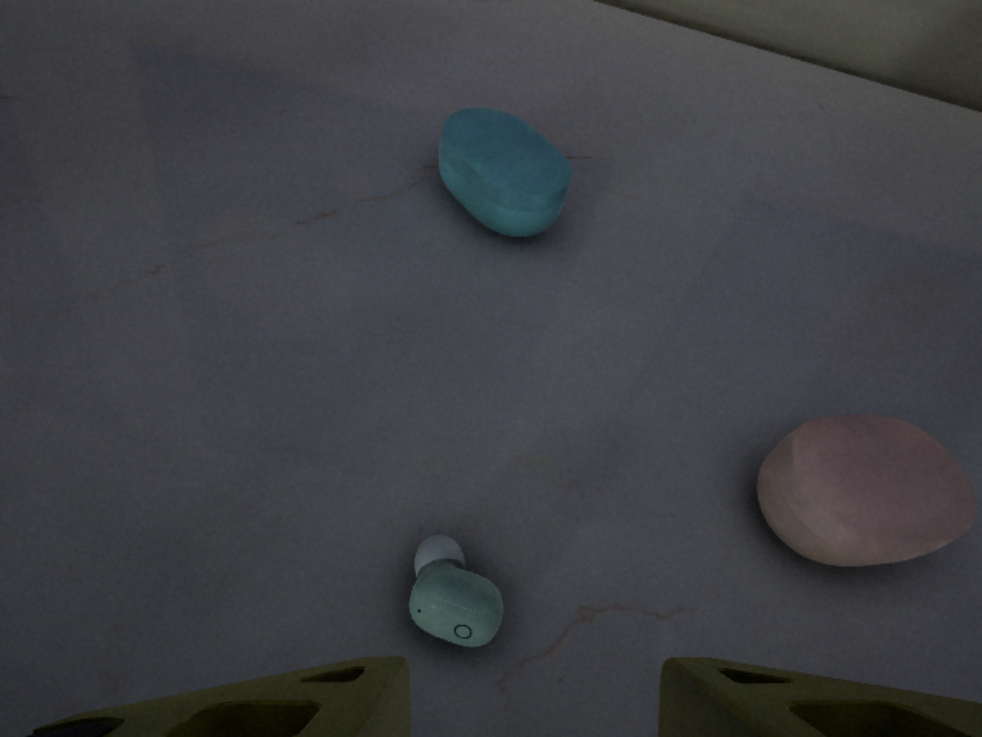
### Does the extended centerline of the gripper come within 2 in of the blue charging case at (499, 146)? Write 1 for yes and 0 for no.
0

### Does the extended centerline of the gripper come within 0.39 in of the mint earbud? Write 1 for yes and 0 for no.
0

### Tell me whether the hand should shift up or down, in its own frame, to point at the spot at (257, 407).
Up.

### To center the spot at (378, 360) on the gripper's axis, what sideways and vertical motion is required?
1.6 in to the left / 1.0 in up.

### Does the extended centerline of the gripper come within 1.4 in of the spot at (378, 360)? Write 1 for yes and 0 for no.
0

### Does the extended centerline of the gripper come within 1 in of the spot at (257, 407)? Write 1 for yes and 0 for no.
0

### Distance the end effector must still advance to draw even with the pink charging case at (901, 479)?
Approximately 3.8 in.

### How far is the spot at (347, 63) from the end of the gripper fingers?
Approximately 12.4 in.

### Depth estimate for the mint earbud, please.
Approximately 5.7 in.

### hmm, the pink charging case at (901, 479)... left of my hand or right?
Right.

